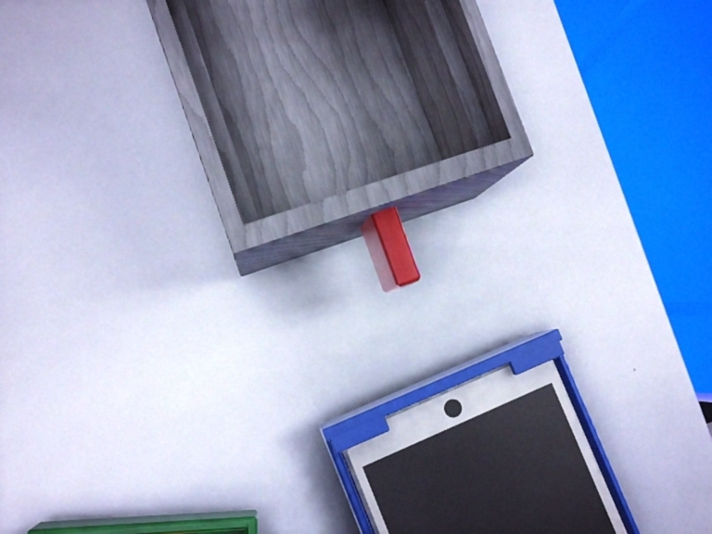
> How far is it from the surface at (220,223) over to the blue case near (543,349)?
89 mm
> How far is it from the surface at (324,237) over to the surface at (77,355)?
69 mm
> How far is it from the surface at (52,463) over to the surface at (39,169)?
74 mm
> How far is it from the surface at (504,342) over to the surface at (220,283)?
77 mm
